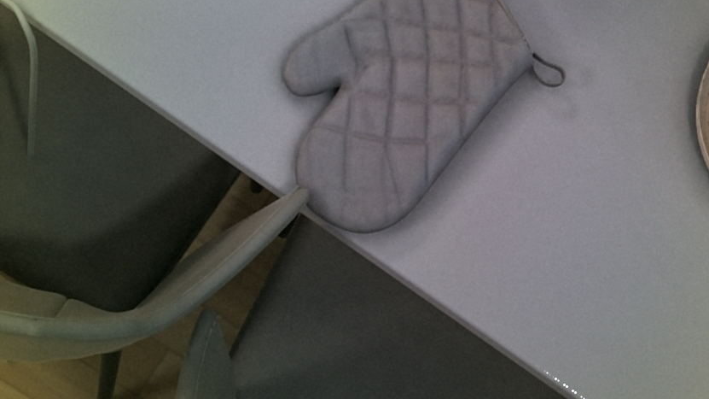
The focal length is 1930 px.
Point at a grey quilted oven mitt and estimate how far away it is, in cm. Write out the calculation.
Position in the image: (363, 181)
Opposite edges: (295, 174), (508, 7)
Apparent size = √((508 − 295)² + (174 − 7)²) = 271 px
Physical size ≈ 25.5 cm
Distance = focal length × physical size ÷ apparent size = 1930 × 25.5 ÷ 271 = 181.6 cm
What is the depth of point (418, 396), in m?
2.032
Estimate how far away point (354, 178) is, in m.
1.704
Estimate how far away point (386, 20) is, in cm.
175.4
